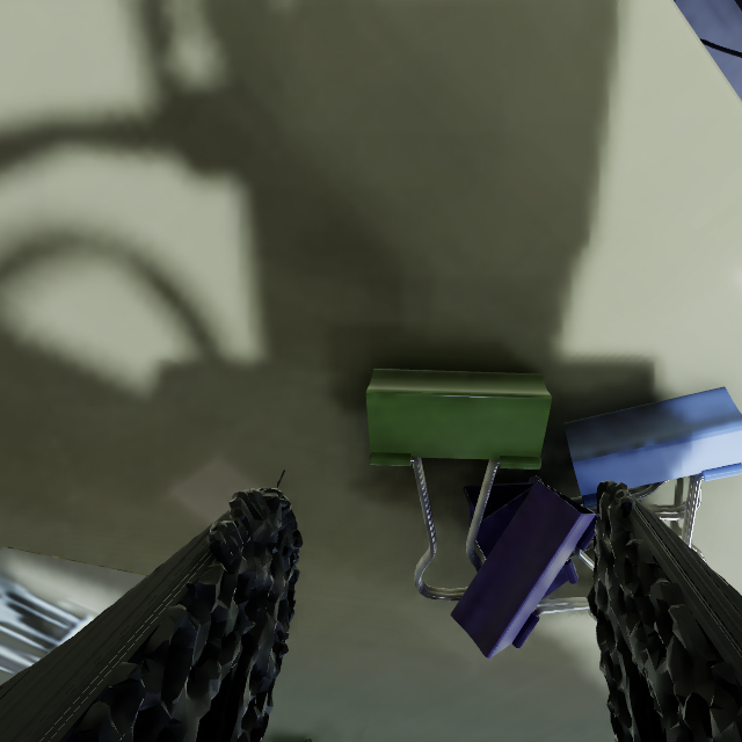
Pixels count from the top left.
1. How far does the arm still need to advance before the fingertips are even with point <465, 388>?
(A) 5.3 cm
(B) 2.8 cm
B
2. Report the distance the blue clip at <642, 455> lies ahead of the fingertips along the gripper's heading.
(A) 9.3 cm
(B) 6.0 cm
(C) 2.5 cm
(D) 3.9 cm
C
3. Which side of the fingers is the blue clip at <642, 455> on, and how far over?
(A) left: 3.6 cm
(B) right: 3.6 cm
B
4. How far ahead of your fingertips is the green clip at <416, 422>, counting only the way the gripper faces?
(A) 1.4 cm
(B) 0.8 cm
(C) 2.5 cm
(D) 4.4 cm
C
5. is the purple clip at <550, 517> on the gripper's right side
(A) Yes
(B) No
A
6. How far do the fingertips need to slide left or right to match up with the green clip at <416, 422>?
Left: 0.5 cm
